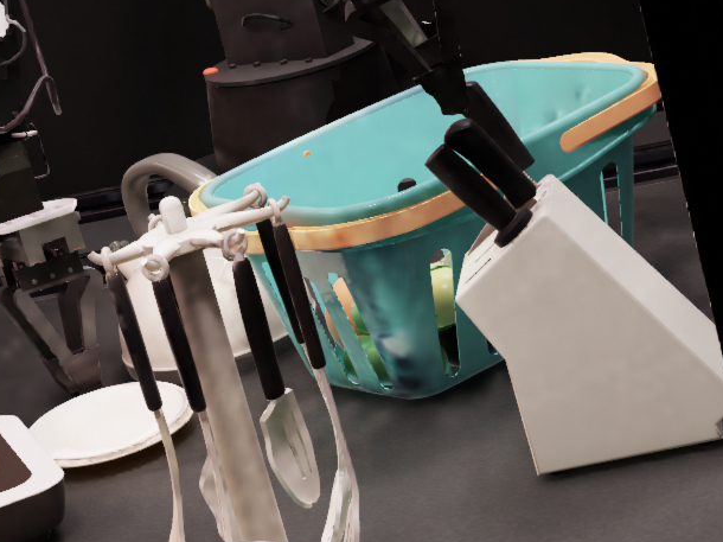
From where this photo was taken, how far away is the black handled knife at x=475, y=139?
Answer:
1.28 meters.
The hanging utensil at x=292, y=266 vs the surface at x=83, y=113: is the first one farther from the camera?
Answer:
No.
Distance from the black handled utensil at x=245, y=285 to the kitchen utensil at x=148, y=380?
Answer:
0.07 meters.
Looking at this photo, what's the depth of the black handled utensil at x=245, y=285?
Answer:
1.10 meters.
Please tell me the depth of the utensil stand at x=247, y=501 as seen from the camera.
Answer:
1.16 meters.
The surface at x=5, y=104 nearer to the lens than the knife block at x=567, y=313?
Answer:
No.
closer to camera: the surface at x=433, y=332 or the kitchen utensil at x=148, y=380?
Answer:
The kitchen utensil at x=148, y=380.
